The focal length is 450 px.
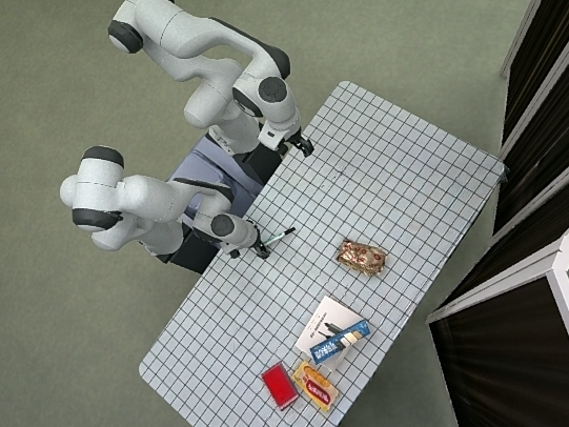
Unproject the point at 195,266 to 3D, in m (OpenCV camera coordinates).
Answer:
(-0.391, 0.232, 1.949)

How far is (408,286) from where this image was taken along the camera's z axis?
154.6 centimetres

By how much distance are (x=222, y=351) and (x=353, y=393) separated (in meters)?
0.480

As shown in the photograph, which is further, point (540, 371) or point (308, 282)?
point (308, 282)

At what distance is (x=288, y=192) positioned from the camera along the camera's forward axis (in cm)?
172.5

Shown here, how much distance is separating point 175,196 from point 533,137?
4.481 ft

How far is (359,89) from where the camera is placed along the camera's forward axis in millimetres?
1784

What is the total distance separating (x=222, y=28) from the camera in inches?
46.16

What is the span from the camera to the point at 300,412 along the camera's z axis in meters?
1.501

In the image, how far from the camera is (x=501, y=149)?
2202mm

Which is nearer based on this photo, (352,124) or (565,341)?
(565,341)

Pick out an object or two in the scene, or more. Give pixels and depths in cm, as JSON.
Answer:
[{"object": "white cardboard box", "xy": [336, 319], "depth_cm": 151.8}, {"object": "yellow snack box", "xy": [308, 377], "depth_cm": 150.9}, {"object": "gold foil snack bag", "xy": [374, 261], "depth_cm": 155.9}, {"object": "blue long box", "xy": [338, 341], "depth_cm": 145.1}]

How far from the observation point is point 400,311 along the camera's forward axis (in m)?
1.528

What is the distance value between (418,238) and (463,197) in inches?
8.33

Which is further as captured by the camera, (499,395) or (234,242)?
(234,242)

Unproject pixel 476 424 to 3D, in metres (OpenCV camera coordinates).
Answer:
(0.625, 0.686, 1.474)

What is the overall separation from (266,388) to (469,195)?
3.187ft

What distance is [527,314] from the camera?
29.22 inches
